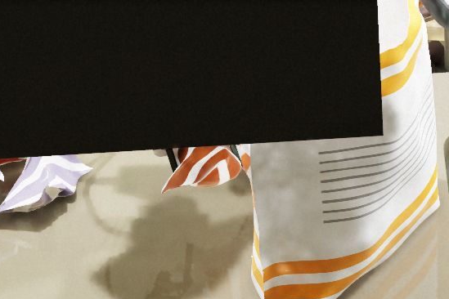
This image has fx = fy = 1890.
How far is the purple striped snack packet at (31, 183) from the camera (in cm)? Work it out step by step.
Real size: about 4.4 cm
Endpoints: (24, 165), (42, 206)
Size in the image = sqrt((42 - 24)^2 + (206 - 165)^2) = 45 px
Depth = focal length * real size / size in the image = 1890 * 4.4 / 45 = 184.8 cm
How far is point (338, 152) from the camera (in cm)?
162.9
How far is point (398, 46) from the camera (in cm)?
158.0
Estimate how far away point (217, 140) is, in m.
1.238
